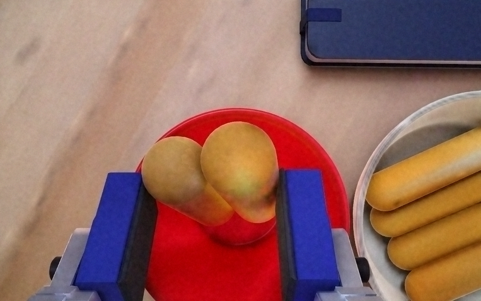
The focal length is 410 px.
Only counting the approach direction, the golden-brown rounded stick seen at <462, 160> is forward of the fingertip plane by 5.2cm.
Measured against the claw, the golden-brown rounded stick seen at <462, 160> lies right.
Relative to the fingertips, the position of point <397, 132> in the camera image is higher.
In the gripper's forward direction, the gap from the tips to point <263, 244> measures 4.0cm.
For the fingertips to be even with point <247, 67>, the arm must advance 11.3cm.
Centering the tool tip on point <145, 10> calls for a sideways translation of 4.5cm left.
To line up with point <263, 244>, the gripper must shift right.
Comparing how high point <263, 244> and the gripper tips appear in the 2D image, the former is lower.
